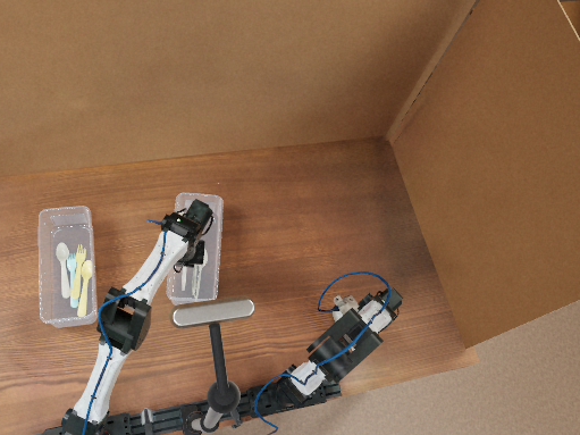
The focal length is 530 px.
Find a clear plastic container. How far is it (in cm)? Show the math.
Pixel: (59, 231)
Opposite edges: (64, 206), (69, 327)
Span in the image = sqrt((69 - 64)**2 + (327 - 206)**2) = 121 px
Actual span ~ 32.4 cm
Depth = focal length * actual span / span in the image = 530 * 32.4 / 121 = 141.9 cm
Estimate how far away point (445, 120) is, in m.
1.458
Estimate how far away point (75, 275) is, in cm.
144.0
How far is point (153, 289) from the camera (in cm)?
109.2
